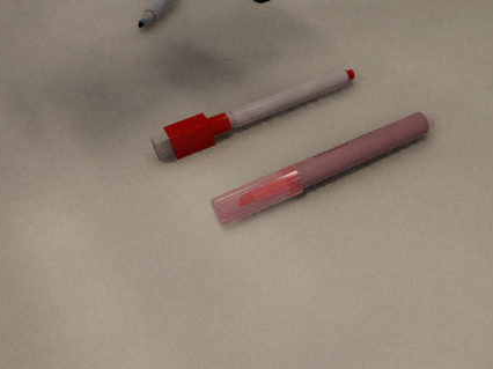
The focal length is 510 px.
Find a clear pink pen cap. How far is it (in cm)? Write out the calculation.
Pixel: (260, 197)
Edge pixels: (214, 213), (299, 176)
Size in pixels = sqrt((299 - 214)^2 + (213 - 176)^2) = 93 px
Actual size ≈ 4.0 cm
Distance = focal length * actual size / size in pixels = 510 * 4.0 / 93 = 21.9 cm
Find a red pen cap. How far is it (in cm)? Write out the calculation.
Pixel: (178, 134)
Edge pixels: (154, 150), (228, 120)
Size in pixels = sqrt((228 - 154)^2 + (150 - 120)^2) = 80 px
Actual size ≈ 4.0 cm
Distance = focal length * actual size / size in pixels = 510 * 4.0 / 80 = 25.5 cm
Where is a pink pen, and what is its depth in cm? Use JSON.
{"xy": [359, 150], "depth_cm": 23.4}
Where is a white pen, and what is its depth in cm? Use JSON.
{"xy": [152, 9], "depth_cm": 36.8}
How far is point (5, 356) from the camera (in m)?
0.192
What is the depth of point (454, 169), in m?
0.233
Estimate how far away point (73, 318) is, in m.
0.201
